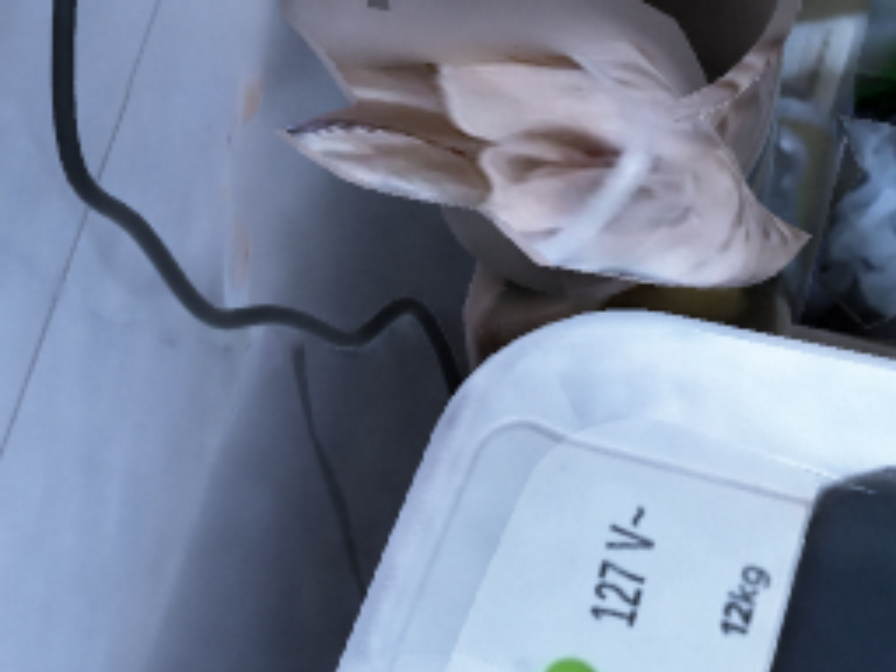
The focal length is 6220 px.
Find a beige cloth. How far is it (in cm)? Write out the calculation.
Pixel: (425, 82)
Endpoints: (287, 143), (720, 143)
Apparent size = 720 - 287 = 433 px
Actual size ≈ 14.5 cm
Depth = focal length · actual size / apparent size = 6220 · 14.5 / 433 = 208.3 cm
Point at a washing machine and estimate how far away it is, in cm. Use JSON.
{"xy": [505, 586], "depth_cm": 205.0}
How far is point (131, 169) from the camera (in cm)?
196.0
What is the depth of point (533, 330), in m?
2.100
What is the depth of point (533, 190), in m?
2.066
